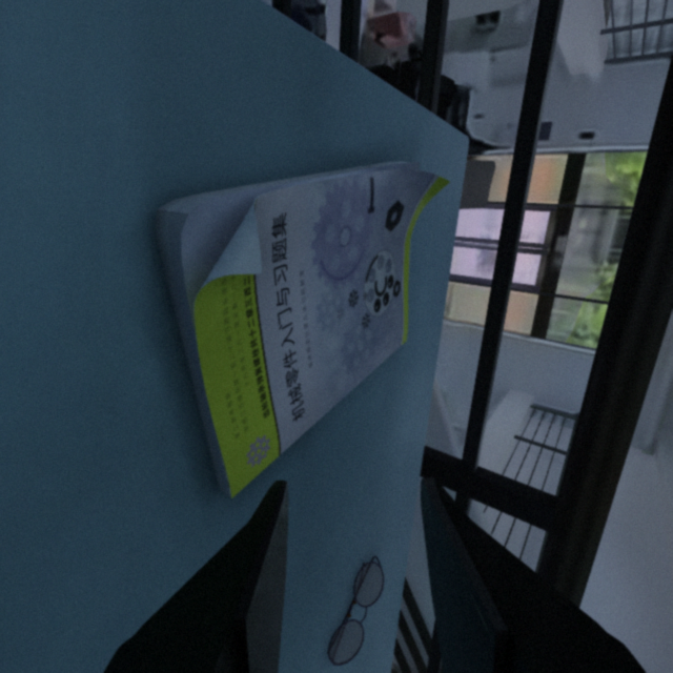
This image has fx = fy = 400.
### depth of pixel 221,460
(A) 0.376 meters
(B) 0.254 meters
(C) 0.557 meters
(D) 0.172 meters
B

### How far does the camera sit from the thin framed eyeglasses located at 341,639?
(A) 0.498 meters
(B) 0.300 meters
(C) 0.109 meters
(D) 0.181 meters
A

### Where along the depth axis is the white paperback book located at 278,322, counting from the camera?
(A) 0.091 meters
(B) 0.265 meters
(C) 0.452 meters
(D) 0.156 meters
B

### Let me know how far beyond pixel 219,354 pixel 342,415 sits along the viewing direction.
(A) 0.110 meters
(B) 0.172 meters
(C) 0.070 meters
B

